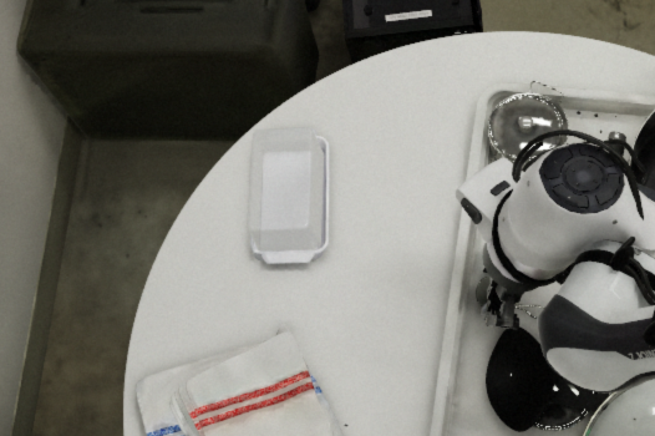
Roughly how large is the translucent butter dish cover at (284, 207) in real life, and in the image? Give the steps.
Real size ~ 15.1 cm
Opposite edges: (283, 251), (287, 128)
Size in pixels = sqrt((287 - 283)**2 + (251 - 128)**2) = 123 px
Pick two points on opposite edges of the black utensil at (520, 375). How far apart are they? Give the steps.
Real size ~ 9.7 cm
Opposite edges: (500, 418), (537, 342)
Size in pixels = sqrt((537 - 500)**2 + (418 - 342)**2) = 85 px
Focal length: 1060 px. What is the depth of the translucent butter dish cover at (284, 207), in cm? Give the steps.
Distance = focal length * real size / size in pixels = 1060 * 15.1 / 123 = 130.1 cm
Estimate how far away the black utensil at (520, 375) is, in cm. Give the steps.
Distance = focal length * real size / size in pixels = 1060 * 9.7 / 85 = 121.0 cm
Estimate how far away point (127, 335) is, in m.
2.069
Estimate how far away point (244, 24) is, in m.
1.850
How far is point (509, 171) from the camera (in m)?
1.065
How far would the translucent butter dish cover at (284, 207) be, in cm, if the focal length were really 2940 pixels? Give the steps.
Distance = focal length * real size / size in pixels = 2940 * 15.1 / 123 = 360.9 cm
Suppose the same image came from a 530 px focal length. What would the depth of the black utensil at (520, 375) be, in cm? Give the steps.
Distance = focal length * real size / size in pixels = 530 * 9.7 / 85 = 60.5 cm
